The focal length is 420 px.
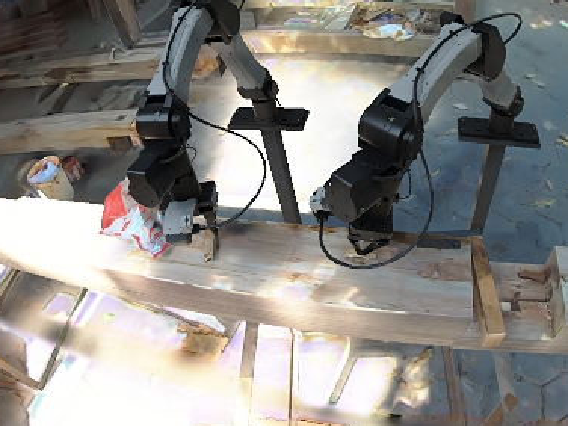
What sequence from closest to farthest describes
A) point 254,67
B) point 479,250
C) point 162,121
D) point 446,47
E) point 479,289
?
point 446,47 → point 162,121 → point 479,289 → point 479,250 → point 254,67

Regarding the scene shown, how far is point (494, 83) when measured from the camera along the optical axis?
2.240 feet

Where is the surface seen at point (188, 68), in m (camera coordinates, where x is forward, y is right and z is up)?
(0.670, -0.167, 0.242)

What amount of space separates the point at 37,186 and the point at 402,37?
2204 mm

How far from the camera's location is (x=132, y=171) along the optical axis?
2.022 ft

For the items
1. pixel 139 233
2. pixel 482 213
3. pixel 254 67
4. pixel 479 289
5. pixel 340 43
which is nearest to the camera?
pixel 479 289

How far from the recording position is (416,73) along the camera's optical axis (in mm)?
540

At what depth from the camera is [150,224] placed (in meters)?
0.829

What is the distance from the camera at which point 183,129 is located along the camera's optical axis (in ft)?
2.116

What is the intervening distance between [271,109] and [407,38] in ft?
5.249

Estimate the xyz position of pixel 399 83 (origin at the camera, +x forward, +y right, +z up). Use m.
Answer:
(0.543, 0.156, 0.180)

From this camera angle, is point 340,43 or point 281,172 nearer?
point 281,172

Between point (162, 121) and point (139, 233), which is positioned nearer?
point (162, 121)

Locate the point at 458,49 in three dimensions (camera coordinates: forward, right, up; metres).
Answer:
(0.537, 0.247, 0.241)

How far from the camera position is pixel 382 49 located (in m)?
2.332

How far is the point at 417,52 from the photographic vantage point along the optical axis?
2275 millimetres

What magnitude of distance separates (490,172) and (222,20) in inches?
29.92

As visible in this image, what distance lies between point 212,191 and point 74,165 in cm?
179.1

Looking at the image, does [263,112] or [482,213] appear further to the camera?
[482,213]

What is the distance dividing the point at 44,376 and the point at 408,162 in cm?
161.0

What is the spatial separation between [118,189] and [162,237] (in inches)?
5.86

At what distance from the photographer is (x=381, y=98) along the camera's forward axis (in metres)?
0.542

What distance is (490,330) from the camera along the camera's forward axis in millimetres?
632
